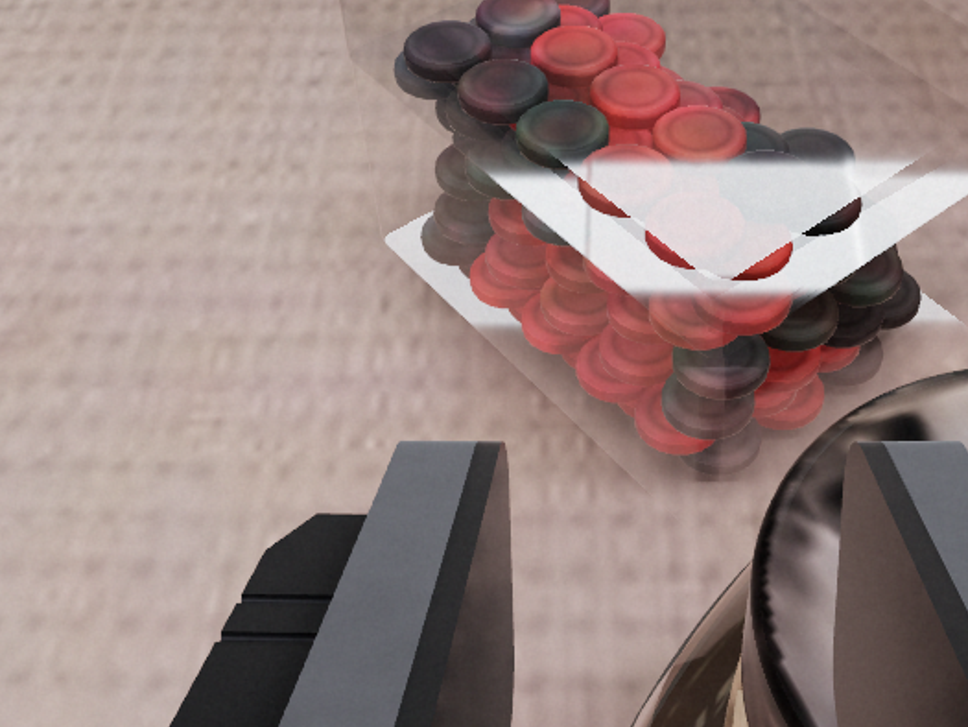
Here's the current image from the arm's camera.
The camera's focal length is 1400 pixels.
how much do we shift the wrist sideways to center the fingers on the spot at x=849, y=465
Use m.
0.011 right
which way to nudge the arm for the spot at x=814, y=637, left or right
right
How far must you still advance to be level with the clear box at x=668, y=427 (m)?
0.148
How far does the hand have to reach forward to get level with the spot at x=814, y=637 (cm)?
4.2
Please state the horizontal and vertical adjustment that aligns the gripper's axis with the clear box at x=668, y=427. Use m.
0.005 right; 0.048 down
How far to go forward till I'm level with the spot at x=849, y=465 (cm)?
0.6
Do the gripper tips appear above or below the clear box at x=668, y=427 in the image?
below
